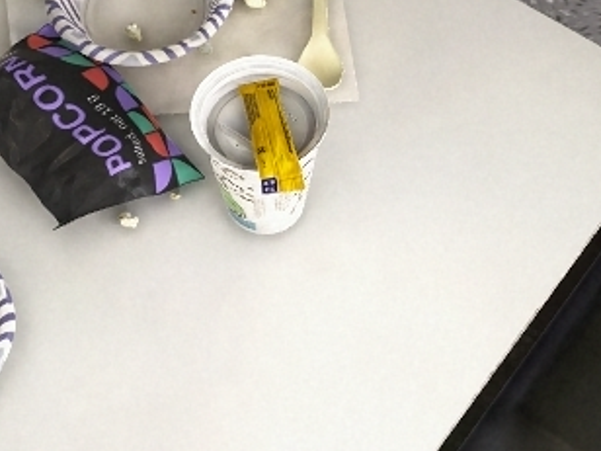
Is the camera more than 50 centimeters away from the black popcorn bag at [38, 81]? (yes/no)
Answer:
Yes.
how about the cream spoon at [317, 63], is it farther than 50 centimeters from the camera
(yes/no)
Answer:
Yes.
Tell me how far into the scene the yellow packet at [276, 174] sits, measured from the camera.
Answer:
78.1 centimeters.
Depth reading at the spot at [346, 41]?
Answer:
99.4 centimeters.
distance from camera to the spot at [14, 213]?
Answer:
92.0 centimeters.
